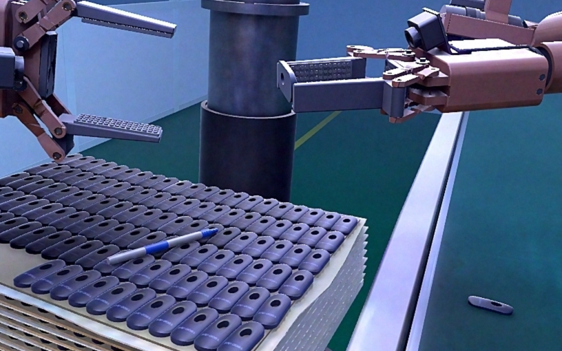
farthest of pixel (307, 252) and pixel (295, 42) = pixel (295, 42)
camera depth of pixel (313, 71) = 19.3 in
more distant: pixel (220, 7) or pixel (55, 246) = pixel (220, 7)
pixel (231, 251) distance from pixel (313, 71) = 9.5 in
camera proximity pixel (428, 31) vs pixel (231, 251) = pixel (428, 31)
